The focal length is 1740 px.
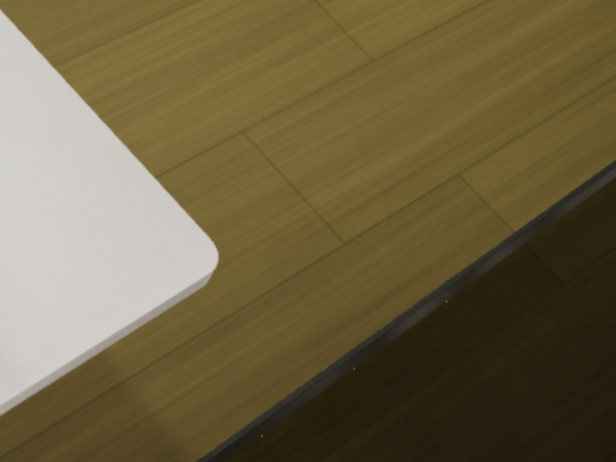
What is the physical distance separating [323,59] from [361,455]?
753 millimetres

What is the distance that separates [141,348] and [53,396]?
6.32 inches

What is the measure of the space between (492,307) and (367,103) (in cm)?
41.6

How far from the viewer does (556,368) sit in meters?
2.75

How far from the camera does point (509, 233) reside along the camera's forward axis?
2876 mm

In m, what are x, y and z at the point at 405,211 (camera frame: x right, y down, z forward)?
(0.156, -0.031, 2.822)

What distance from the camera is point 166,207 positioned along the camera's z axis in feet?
5.49

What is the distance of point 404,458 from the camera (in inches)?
100.13

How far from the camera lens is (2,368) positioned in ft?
4.94

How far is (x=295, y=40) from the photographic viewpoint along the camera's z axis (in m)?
2.96

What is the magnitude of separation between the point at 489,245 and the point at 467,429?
35.8 centimetres

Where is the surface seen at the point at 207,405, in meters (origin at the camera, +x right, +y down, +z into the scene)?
(-0.142, 0.246, 2.472)

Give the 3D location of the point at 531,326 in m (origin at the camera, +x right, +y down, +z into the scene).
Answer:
(0.350, 0.149, 2.777)

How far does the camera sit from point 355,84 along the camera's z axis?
2949mm

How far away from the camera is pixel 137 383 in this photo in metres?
2.45

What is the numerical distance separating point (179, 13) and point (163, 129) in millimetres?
259

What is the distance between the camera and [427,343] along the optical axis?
268.1 centimetres

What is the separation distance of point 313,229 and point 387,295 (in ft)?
0.51
